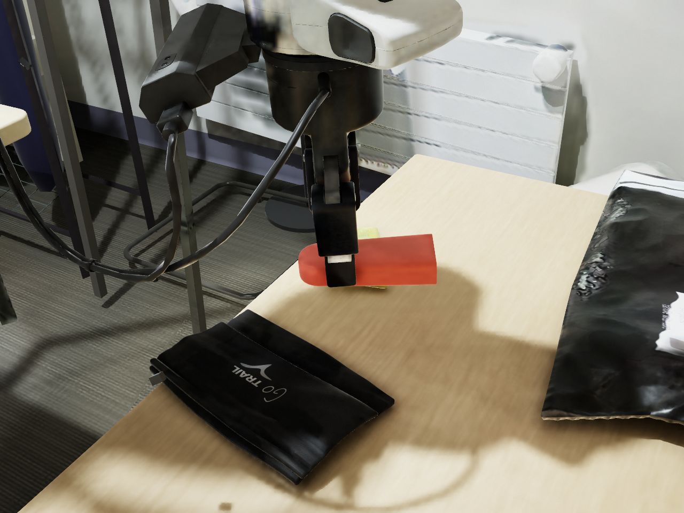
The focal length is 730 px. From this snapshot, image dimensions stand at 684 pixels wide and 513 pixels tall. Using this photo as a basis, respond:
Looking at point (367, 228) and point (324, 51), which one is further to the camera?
point (367, 228)

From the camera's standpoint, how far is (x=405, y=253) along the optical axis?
54.1 cm

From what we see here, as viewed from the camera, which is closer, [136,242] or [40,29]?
[40,29]

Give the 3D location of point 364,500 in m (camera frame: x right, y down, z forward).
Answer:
(0.014, 0.155, 0.463)

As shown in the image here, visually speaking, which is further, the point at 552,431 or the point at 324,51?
the point at 552,431

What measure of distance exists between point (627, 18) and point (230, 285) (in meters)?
1.17

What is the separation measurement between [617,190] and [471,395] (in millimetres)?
326

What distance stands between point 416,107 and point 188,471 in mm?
1591

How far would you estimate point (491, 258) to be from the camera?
2.229 feet

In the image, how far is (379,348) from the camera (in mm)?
582

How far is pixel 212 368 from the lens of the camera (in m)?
0.55

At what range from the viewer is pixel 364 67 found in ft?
1.43

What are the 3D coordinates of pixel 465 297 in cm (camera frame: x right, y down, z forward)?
(10.8, 3.6, 63.2)

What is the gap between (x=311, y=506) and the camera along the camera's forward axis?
0.46m

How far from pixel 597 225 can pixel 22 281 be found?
1.73 metres

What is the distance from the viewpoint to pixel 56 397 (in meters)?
1.63

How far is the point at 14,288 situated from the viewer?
1.99m

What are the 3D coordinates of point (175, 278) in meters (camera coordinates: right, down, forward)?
(-0.458, 0.061, 1.994)

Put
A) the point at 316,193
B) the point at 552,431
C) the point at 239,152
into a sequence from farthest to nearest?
the point at 239,152, the point at 552,431, the point at 316,193

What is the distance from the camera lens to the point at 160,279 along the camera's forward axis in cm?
199.2

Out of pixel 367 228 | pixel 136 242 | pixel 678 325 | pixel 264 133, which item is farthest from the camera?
pixel 264 133

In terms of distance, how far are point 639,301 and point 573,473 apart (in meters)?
0.18

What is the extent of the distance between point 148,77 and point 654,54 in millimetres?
1530
